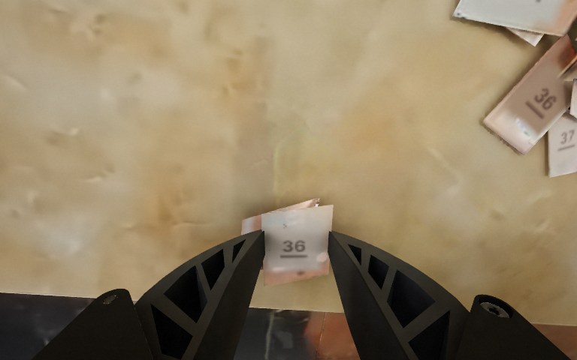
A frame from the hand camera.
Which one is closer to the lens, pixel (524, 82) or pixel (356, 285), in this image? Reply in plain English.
The nearer to the camera, of pixel (524, 82) and pixel (356, 285), is pixel (356, 285).

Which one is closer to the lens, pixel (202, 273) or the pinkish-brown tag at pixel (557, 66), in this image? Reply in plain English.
The nearer to the camera, of pixel (202, 273) and the pinkish-brown tag at pixel (557, 66), is pixel (202, 273).

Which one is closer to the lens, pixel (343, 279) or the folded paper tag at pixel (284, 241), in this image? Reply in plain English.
The nearer to the camera, of pixel (343, 279) and the folded paper tag at pixel (284, 241), is pixel (343, 279).

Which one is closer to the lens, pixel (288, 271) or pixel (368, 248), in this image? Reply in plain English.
The nearer to the camera, of pixel (288, 271) and pixel (368, 248), is pixel (368, 248).

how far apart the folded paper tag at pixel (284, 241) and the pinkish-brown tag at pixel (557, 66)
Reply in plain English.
The real-world distance between the folded paper tag at pixel (284, 241) and the pinkish-brown tag at pixel (557, 66) is approximately 161 millimetres.

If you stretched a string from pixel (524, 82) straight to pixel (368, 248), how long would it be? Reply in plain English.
The Euclidean distance from pixel (524, 82) to pixel (368, 248) measures 120 millimetres.

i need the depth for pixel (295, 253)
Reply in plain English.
The estimated depth of pixel (295, 253) from the camera is 114 millimetres.

